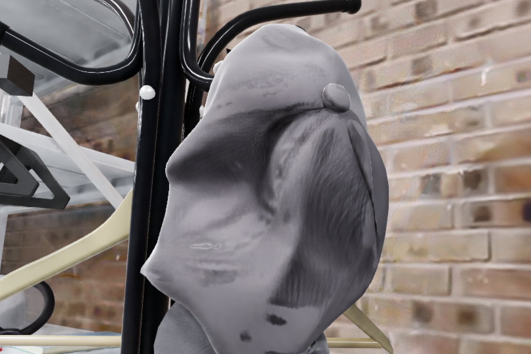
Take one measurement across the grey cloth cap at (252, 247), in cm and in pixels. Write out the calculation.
Real size ~ 12.2 cm
Edge pixels: (160, 230), (375, 272)
Size in pixels = sqrt((375 - 160)**2 + (272 - 230)**2) = 219 px
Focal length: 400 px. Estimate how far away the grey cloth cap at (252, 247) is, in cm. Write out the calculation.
Depth = focal length * real size / size in pixels = 400 * 12.2 / 219 = 22.3 cm
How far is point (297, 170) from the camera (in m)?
0.195
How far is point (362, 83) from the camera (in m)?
0.855
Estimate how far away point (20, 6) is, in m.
1.049
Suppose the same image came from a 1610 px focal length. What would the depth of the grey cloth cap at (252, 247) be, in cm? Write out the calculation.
Depth = focal length * real size / size in pixels = 1610 * 12.2 / 219 = 89.7 cm
